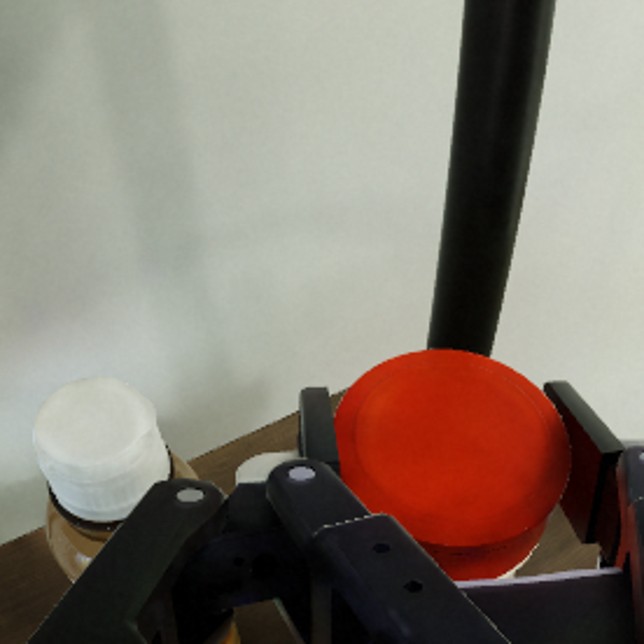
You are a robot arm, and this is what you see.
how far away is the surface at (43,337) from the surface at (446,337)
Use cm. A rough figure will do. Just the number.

21

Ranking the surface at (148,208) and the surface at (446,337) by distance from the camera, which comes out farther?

surface at (148,208)

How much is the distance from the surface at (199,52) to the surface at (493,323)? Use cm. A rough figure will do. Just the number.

18

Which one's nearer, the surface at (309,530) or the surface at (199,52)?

surface at (309,530)

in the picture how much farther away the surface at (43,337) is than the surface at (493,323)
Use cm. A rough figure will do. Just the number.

7

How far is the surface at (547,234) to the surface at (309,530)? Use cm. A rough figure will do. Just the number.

50

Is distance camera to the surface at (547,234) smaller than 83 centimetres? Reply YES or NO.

YES

